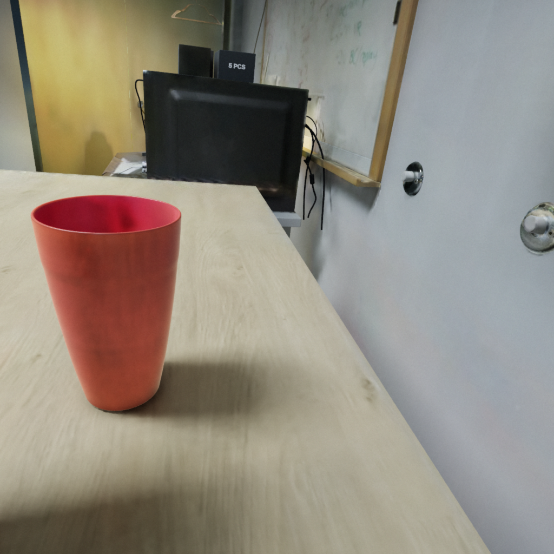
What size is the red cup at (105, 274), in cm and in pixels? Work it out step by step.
True span ≈ 14.3 cm
Edges: (105, 194), (105, 409)
Span in pixels = 409 − 194 = 215 px
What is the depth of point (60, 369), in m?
0.297
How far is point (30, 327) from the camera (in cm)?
34.2
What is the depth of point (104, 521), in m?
0.198
